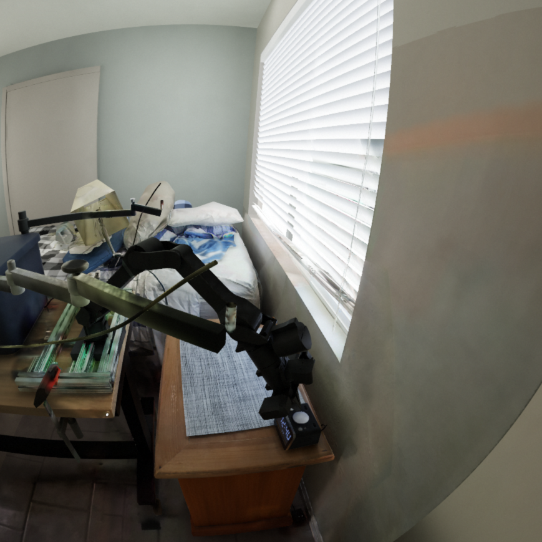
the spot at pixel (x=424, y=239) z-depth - 45.9 cm
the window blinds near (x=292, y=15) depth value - 110.2 cm
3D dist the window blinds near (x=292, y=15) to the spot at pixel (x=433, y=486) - 180.7 cm
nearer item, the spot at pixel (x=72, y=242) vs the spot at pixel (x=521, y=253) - the spot at pixel (x=521, y=253)
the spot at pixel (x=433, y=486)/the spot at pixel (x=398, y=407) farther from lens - the spot at pixel (x=398, y=407)
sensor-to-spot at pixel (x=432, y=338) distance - 43.3 cm
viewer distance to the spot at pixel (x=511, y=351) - 27.8 cm
